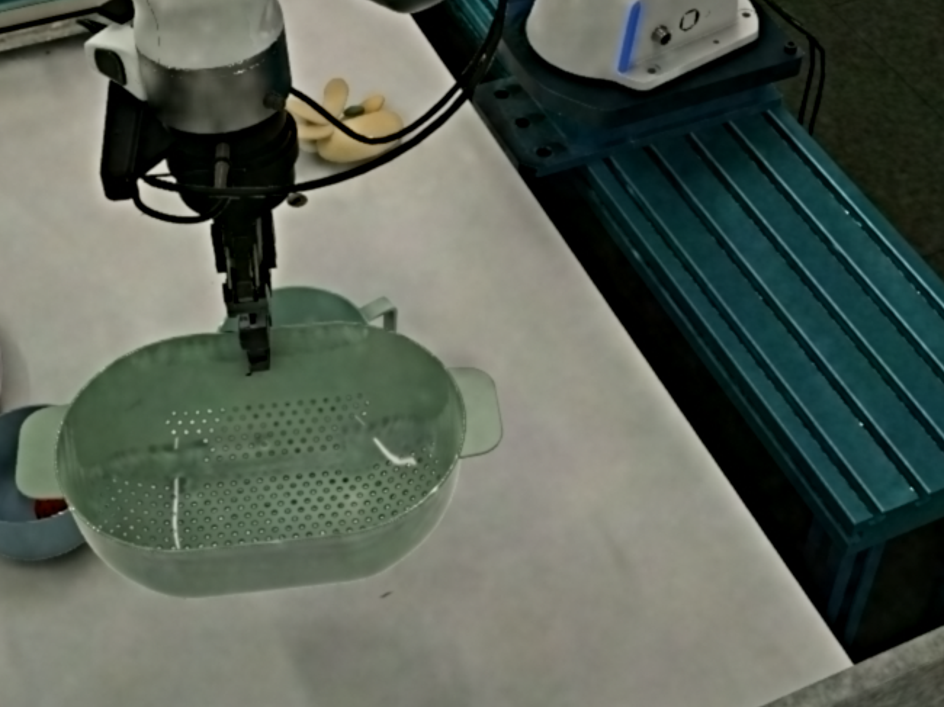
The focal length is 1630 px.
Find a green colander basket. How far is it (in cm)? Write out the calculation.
Position in the image: (48, 468)
Endpoints: (16, 484), (502, 435)
Apparent span = √((502 − 16)² + (484 − 435)²) = 488 px
Physical span ≈ 30.9 cm
Depth = focal length × physical span ÷ apparent span = 1630 × 30.9 ÷ 488 = 103.2 cm
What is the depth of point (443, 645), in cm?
118.3
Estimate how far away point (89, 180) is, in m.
1.527
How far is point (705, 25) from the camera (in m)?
1.540
